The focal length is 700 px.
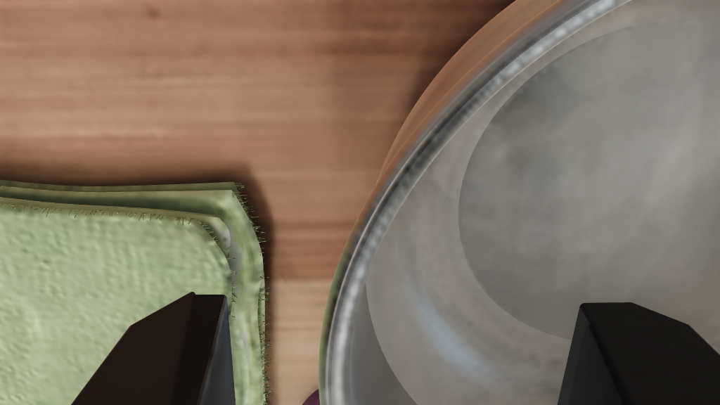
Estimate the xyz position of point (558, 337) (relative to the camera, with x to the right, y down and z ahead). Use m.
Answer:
(0.042, 0.028, 0.147)

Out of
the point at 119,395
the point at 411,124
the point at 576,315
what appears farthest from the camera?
the point at 576,315

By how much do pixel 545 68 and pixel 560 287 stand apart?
1.85 inches

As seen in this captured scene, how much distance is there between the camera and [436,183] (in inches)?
4.98

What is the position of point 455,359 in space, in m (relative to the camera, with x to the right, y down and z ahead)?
(0.019, 0.032, 0.141)

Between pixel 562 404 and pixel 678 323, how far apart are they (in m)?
0.020

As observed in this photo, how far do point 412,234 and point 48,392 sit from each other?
3.18 inches

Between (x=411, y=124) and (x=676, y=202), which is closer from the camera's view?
(x=411, y=124)

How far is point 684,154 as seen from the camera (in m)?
0.125

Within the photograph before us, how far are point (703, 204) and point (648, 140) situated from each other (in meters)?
0.019

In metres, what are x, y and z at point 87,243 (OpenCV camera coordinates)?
(-0.047, 0.007, 0.122)

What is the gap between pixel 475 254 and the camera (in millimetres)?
135

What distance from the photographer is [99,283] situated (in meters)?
0.127

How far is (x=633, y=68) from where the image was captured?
117mm

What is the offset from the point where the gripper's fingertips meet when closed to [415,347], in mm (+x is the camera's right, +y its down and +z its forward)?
(5, 6, 45)

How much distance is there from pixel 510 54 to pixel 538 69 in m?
0.053

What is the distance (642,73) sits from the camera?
11.7cm

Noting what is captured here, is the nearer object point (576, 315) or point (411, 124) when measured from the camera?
point (411, 124)

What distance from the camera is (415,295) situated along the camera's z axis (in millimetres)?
135

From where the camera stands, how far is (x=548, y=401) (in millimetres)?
148

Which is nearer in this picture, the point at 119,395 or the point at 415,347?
the point at 119,395

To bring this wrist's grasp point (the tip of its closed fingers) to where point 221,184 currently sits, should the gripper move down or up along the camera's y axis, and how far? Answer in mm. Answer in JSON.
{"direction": "up", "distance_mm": 25}

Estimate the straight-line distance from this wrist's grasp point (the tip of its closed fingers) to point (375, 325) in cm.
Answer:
3.1

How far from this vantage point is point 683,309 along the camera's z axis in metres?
0.143

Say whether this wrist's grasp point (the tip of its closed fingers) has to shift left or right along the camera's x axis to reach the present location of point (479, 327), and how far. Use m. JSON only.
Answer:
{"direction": "right", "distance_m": 0.019}

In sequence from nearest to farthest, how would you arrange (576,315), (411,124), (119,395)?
(119,395) → (411,124) → (576,315)
